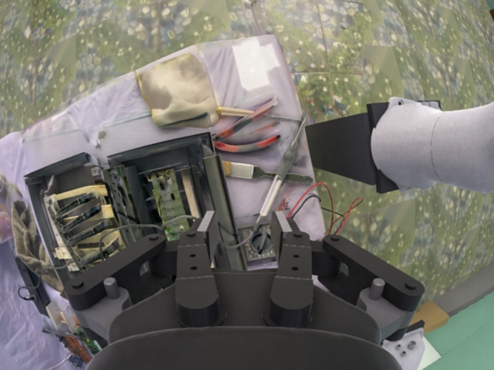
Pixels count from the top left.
Input: How far does the hand have to reach forward to get level with the dark grey cable at x=186, y=216?
A. 77.8 cm
B. 25.4 cm
C. 44.5 cm
D. 14.5 cm
Output: D.
Input: what's the forward distance to the soldering iron at x=289, y=155 from the fingertips along the gripper's pointing direction
A. 22.6 cm
B. 12.8 cm
C. 39.9 cm
D. 7.3 cm
Output: A.
Input: How far must I translate sideways so my jaws align with the paint brush at x=255, y=173?
Output: Right: 1.8 cm
Input: Given the gripper's current pointing direction, how far ahead of the fingertips is the beige cloth at x=182, y=84?
A. 38.6 cm
B. 8.1 cm
C. 22.9 cm
D. 13.6 cm
Output: C.
